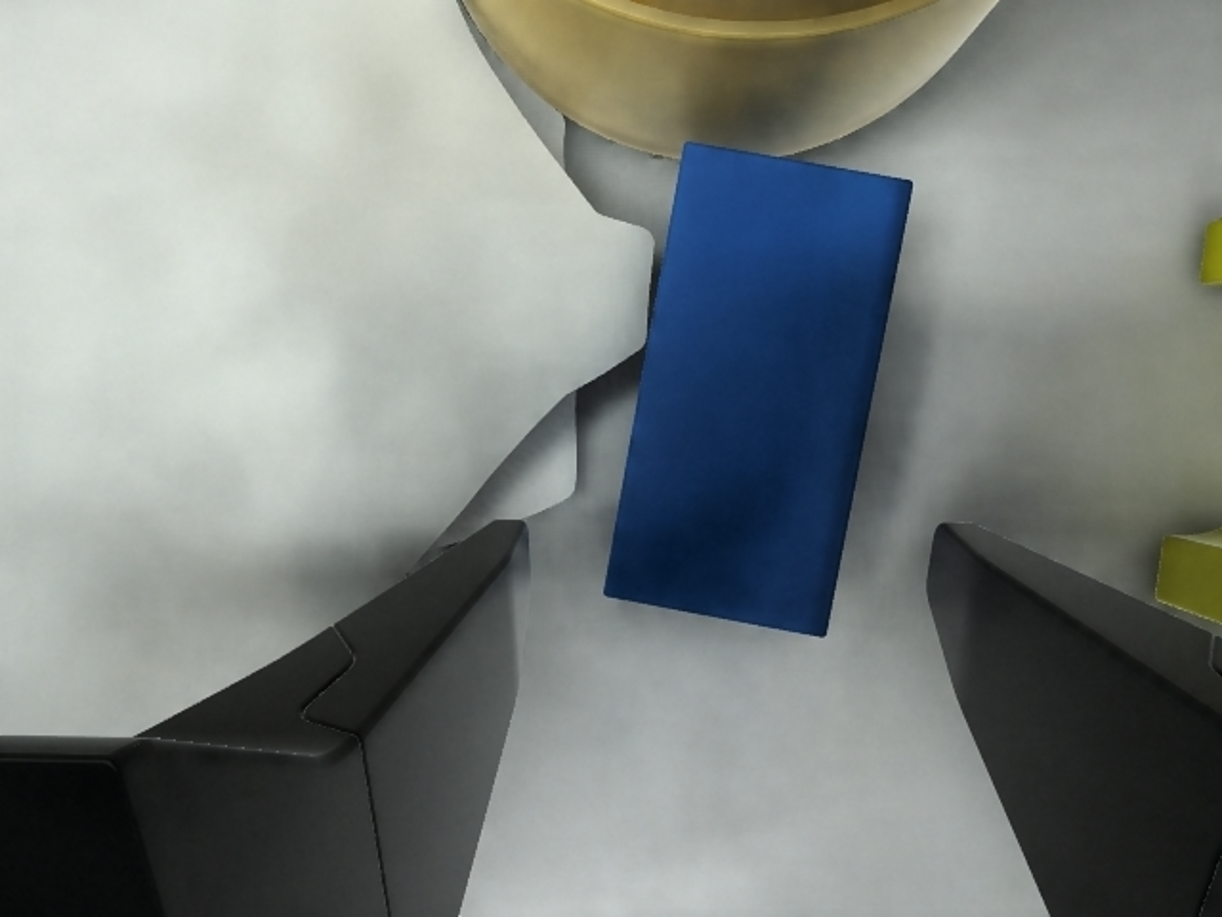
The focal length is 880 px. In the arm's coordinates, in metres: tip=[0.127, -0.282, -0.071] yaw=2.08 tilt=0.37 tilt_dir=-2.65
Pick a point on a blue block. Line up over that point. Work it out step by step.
Blue block: at (728, 509)
Spot straight below the gripper: (725, 556)
Gap right in the picture ≈ 0.001 m
Gap up in the picture ≈ 0.005 m
Picture right, in the arm's axes = (cos(yaw), sin(yaw)) = (cos(2.08), sin(2.08)) = (-0.487, 0.873)
Picture up, in the arm's axes = (-sin(yaw), cos(yaw)) = (-0.873, -0.487)
Move = gap right × picture right + gap up × picture up = 0.001 × (-0.487, 0.873) + 0.005 × (-0.873, -0.487) = (-0.005, -0.002) m
Goal = tip + move = (0.127, -0.282) + (-0.005, -0.002) = (0.122, -0.284) m
Length of the move = √((-0.005)² + (-0.002)²) = 0.005 m
Lined up before moving (within 0.02 m)? 0.005 < 0.02, so yes
